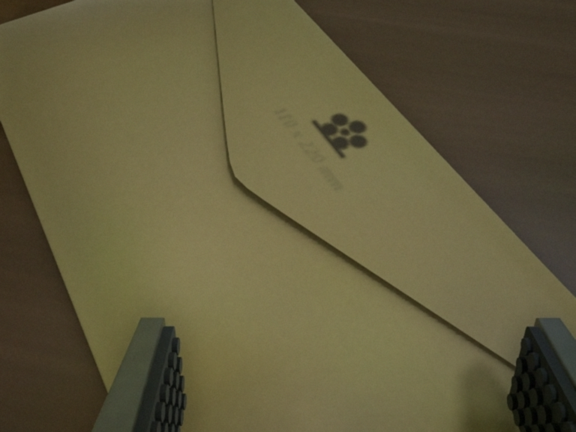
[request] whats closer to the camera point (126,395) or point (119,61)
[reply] point (126,395)
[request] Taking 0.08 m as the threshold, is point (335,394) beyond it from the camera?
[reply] yes
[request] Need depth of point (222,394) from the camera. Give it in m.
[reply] 0.132 m
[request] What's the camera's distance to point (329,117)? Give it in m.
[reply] 0.178 m
